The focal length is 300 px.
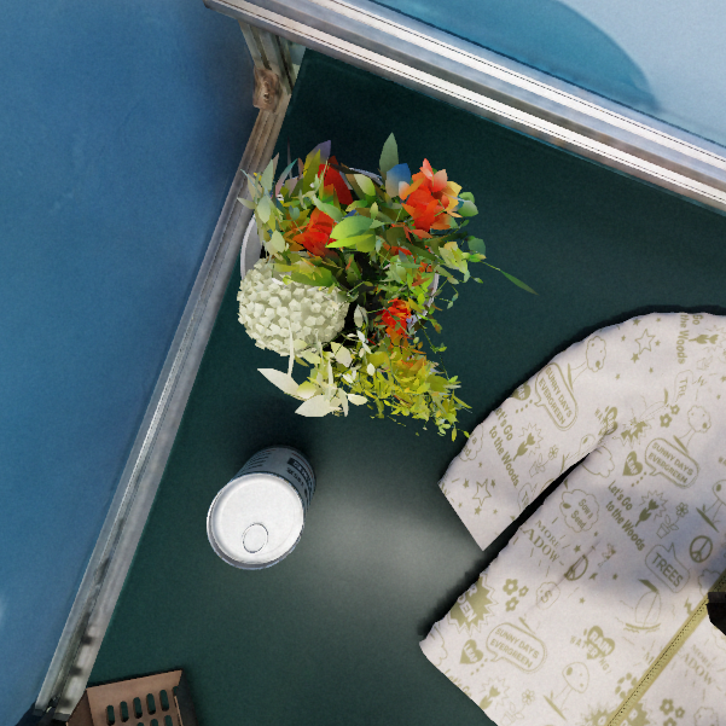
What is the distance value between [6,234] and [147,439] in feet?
0.82

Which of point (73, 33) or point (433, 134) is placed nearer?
point (73, 33)

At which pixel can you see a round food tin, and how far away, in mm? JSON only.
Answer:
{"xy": [267, 487], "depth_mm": 270}

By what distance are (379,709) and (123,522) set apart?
0.33 meters

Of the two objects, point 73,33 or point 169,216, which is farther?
point 169,216

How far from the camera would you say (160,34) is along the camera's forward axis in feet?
0.67

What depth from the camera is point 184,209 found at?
0.977ft

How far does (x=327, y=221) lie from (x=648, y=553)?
455 millimetres

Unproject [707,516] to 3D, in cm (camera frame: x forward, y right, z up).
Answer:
(31.4, 37.7, -16.0)

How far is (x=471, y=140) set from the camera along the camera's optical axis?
291mm

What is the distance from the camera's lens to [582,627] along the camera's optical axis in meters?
0.33

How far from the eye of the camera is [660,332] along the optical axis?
0.964 feet

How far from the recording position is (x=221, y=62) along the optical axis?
0.858 ft

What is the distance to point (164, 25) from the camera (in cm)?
20.4

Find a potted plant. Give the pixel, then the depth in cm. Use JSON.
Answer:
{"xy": [361, 289], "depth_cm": 16.3}

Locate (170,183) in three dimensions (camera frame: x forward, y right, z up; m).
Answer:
(0.270, -0.168, 0.167)

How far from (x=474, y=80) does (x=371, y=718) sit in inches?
23.23

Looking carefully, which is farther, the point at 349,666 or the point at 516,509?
the point at 349,666

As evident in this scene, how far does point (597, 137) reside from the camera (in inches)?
8.16
